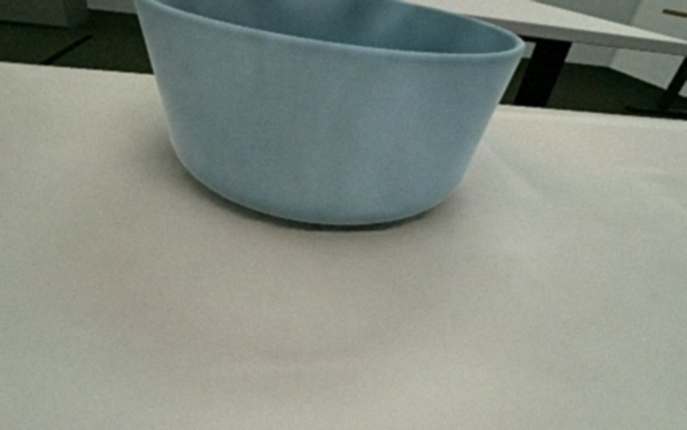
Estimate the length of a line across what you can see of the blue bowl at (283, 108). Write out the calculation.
Actual span ≈ 8.5 cm
Opposite edges: (163, 112), (493, 112)
Span in pixels = 493 - 163 = 330 px
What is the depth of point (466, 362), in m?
0.08
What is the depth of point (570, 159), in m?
0.18
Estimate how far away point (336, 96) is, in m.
0.08
